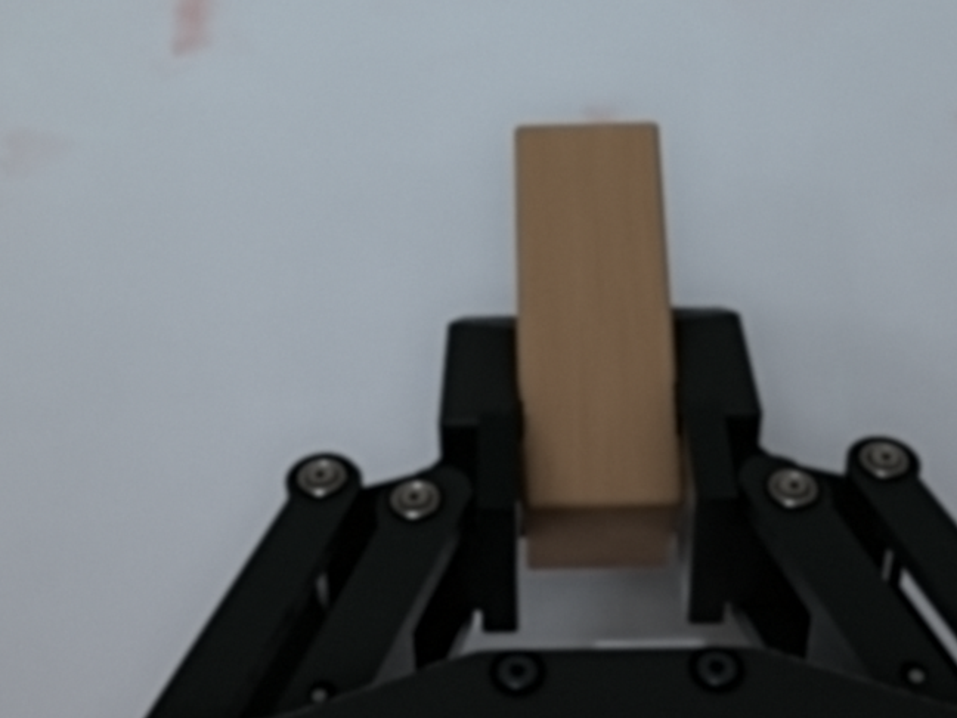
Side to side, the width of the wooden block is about 17 mm.
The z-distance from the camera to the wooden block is 165 mm.
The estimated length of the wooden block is 51 mm.
